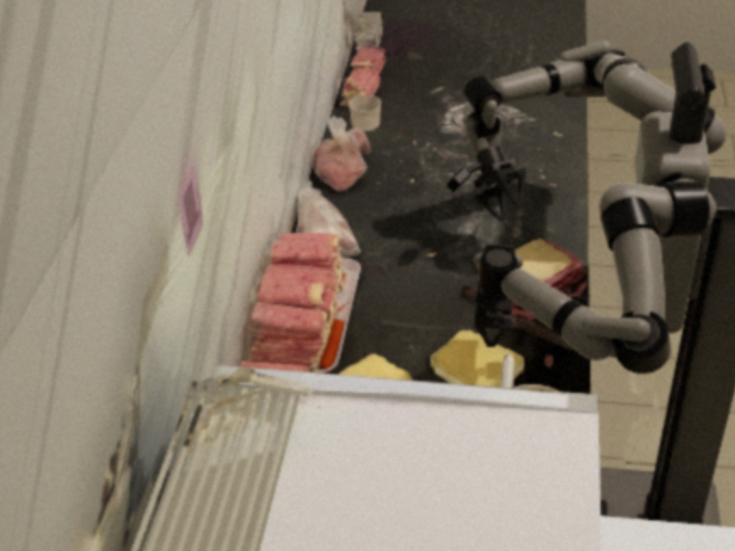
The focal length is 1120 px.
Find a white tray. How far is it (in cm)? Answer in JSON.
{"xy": [349, 289], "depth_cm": 236.2}
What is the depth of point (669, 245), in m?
2.075
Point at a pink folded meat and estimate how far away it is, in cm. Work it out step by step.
Pixel: (279, 291)
Endpoints: (260, 290), (321, 294)
Size in the image = sqrt((321 - 260)^2 + (294 - 290)^2) = 61 px
Real size: about 11.8 cm
Depth = focal length * real size / size in the image = 1120 * 11.8 / 61 = 216.7 cm
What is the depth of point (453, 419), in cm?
149.2
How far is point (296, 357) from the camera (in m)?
2.154
